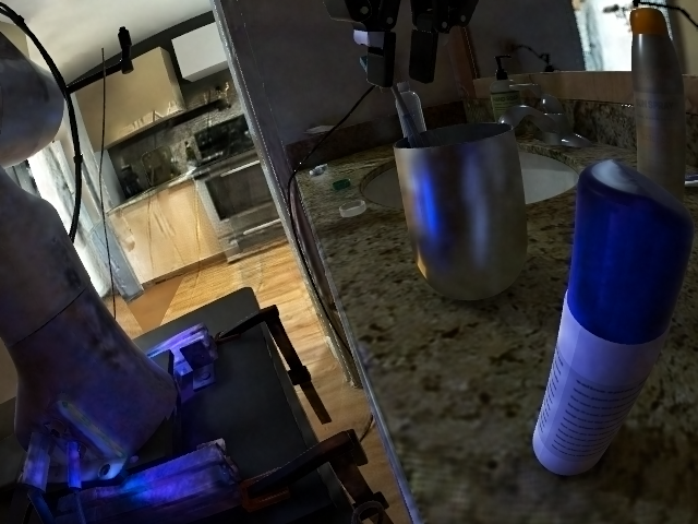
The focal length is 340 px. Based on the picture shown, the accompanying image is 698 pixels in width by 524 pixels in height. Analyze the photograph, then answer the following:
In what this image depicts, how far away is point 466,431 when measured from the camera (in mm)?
140

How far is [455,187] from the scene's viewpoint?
175 millimetres

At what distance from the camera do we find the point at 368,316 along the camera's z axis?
0.244m

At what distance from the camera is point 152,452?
0.737ft

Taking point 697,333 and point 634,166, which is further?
point 634,166

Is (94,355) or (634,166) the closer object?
(94,355)

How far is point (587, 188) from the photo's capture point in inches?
2.38

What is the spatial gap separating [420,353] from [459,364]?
2.6 cm

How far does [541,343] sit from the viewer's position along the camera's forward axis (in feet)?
0.559

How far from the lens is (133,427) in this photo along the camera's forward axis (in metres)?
0.231

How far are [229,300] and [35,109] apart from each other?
0.450m

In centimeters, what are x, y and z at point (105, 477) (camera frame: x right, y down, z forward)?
(-21.2, 18.7, 19.7)

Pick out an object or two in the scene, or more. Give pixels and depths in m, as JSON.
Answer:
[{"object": "silver toothbrush holder", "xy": [453, 181], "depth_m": 0.174}, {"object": "tap", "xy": [558, 130], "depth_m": 0.506}, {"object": "silver-grey bottle", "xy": [664, 120], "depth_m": 0.177}]

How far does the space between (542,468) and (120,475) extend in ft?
1.014

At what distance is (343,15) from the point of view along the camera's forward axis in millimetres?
154

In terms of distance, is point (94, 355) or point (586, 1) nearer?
point (94, 355)

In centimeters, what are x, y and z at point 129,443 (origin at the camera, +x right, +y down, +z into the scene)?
(-19.3, 15.9, 22.3)

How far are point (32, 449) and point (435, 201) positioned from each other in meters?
0.384
